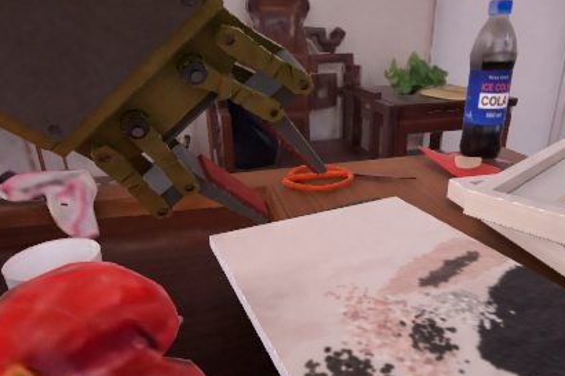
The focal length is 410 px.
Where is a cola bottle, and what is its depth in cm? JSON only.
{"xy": [487, 61], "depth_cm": 58.9}
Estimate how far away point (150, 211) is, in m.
0.21
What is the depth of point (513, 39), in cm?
58.1
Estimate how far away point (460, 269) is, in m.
0.32
